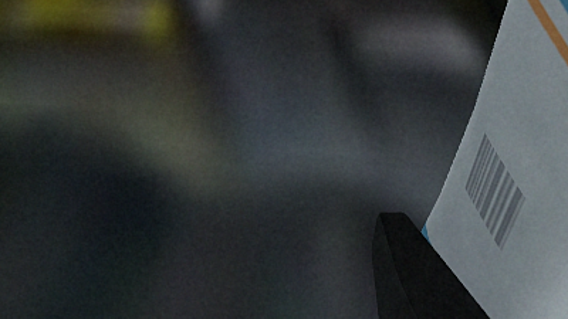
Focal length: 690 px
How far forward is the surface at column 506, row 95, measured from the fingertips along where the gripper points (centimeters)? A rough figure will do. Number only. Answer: 3
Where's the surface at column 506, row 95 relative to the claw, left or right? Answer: right
